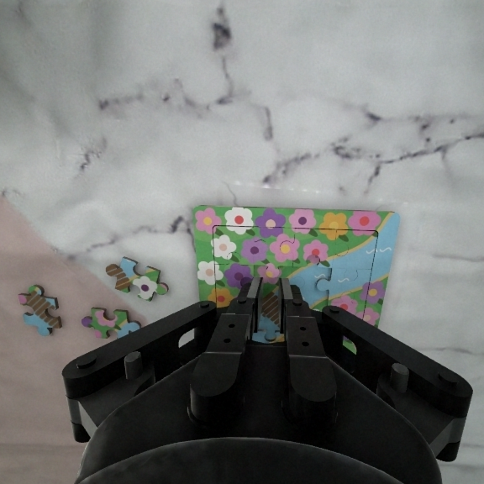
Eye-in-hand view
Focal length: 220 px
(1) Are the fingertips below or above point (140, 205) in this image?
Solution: In the image, the fingertips are below point (140, 205).
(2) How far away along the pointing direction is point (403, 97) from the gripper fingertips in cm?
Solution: 1 centimetre.
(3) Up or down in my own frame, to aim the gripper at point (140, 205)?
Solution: You'd move up.
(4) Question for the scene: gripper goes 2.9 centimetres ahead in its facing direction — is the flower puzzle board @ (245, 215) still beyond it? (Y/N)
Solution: N.
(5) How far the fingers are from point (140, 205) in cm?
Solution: 11 centimetres.
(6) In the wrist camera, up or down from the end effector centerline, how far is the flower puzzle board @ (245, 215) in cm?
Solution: Up by 5 centimetres.
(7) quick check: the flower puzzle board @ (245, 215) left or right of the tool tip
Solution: Left.
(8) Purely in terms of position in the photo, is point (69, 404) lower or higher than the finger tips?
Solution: In the photo, point (69, 404) appears lower than the finger tips.
